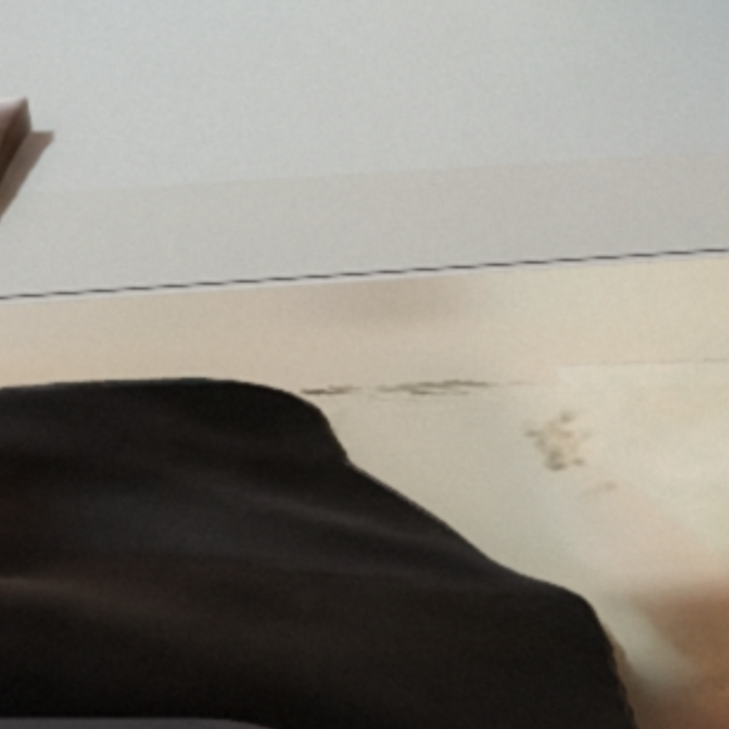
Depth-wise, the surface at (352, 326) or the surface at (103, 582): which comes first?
the surface at (103, 582)
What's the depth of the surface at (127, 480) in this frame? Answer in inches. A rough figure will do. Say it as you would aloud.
ten inches
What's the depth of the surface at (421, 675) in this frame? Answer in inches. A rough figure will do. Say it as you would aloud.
eight inches
